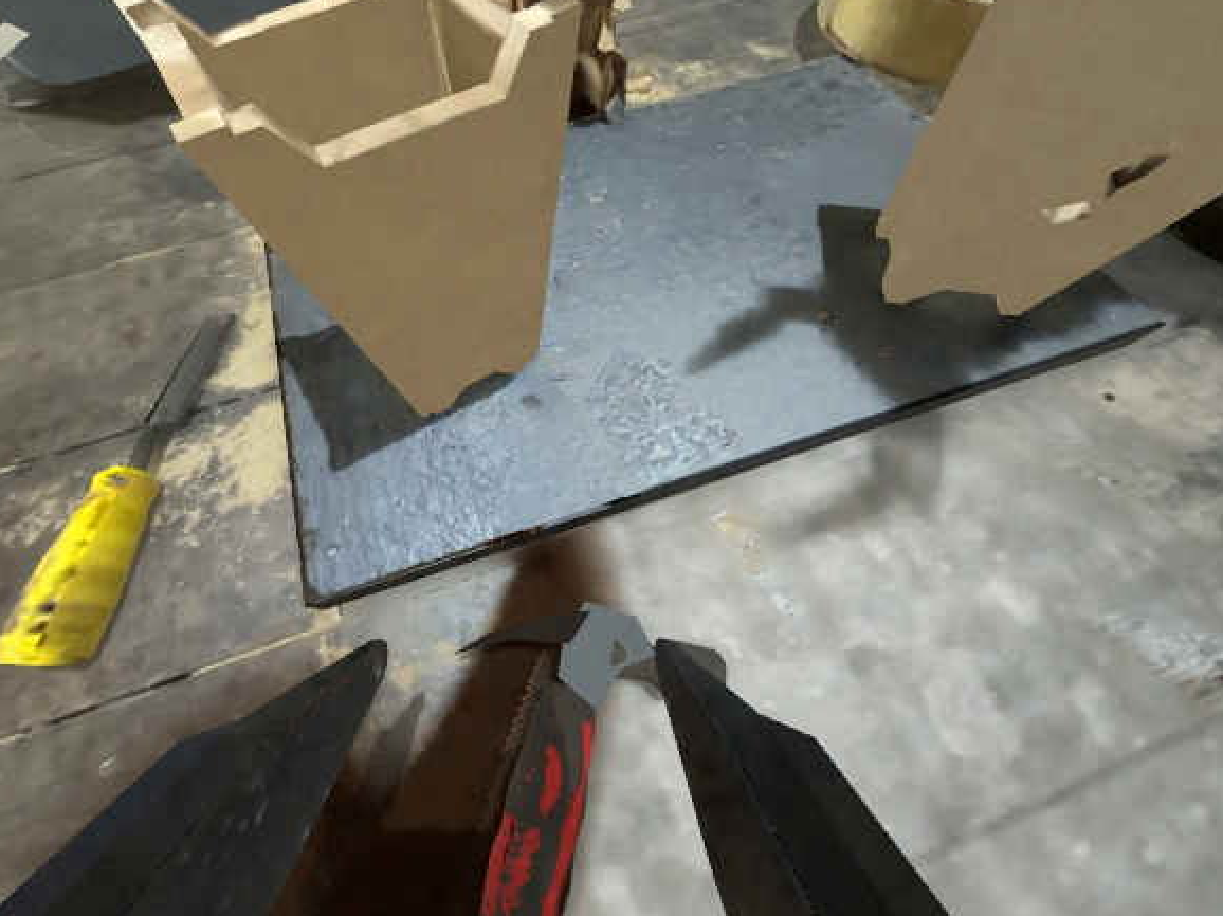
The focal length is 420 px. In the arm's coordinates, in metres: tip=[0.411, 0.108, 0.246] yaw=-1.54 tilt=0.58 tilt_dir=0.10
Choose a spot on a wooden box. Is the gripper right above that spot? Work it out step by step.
Wooden box: at (364, 89)
Going straight down, the gripper lands at: (555, 649)
Gap right in the image ≈ -0.075 m
Gap up in the image ≈ 0.221 m
Image right, in the arm's axes = (cos(yaw), sin(yaw)) = (cos(-1.54), sin(-1.54)) = (0.031, -1.000)
Image up, in the arm's axes = (-sin(yaw), cos(yaw)) = (1.000, 0.031)
Move = gap right × image right + gap up × image up = -0.075 × (0.031, -1.000) + 0.221 × (1.000, 0.031) = (0.219, 0.082) m
New position = tip + move = (0.411, 0.108) + (0.219, 0.082) = (0.630, 0.190) m
Length of the move = √(0.219² + 0.082²) = 0.234 m
Lined up (within 0.02 m)? 0.234 ≥ 0.02, so no
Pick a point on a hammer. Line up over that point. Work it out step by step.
Hammer: at (534, 853)
Going straight down, the gripper lands at: (555, 649)
Gap right in the image ≈ -0.007 m
Gap up in the image ≈ -0.075 m
Image right, in the arm's axes = (cos(yaw), sin(yaw)) = (cos(-1.54), sin(-1.54)) = (0.031, -1.000)
Image up, in the arm's axes = (-sin(yaw), cos(yaw)) = (1.000, 0.031)
Move = gap right × image right + gap up × image up = -0.007 × (0.031, -1.000) + (-0.075) × (1.000, 0.031) = (-0.075, 0.005) m
New position = tip + move = (0.411, 0.108) + (-0.075, 0.005) = (0.336, 0.113) m
Length of the move = √((-0.075)² + 0.005²) = 0.075 m
Already lined up (within 0.02 m)? 0.075 ≥ 0.02, so no
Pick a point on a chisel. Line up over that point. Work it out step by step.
Chisel: at (83, 587)
Going straight down, the gripper lands at: (555, 649)
Gap right in the image ≈ -0.252 m
Gap up in the image ≈ 0.032 m
Image right, in the arm's axes = (cos(yaw), sin(yaw)) = (cos(-1.54), sin(-1.54)) = (0.031, -1.000)
Image up, in the arm's axes = (-sin(yaw), cos(yaw)) = (1.000, 0.031)
Move = gap right × image right + gap up × image up = -0.252 × (0.031, -1.000) + 0.032 × (1.000, 0.031) = (0.024, 0.253) m
New position = tip + move = (0.411, 0.108) + (0.024, 0.253) = (0.435, 0.361) m
Length of the move = √(0.024² + 0.253²) = 0.254 m
Already lined up (within 0.02 m)? 0.254 ≥ 0.02, so no
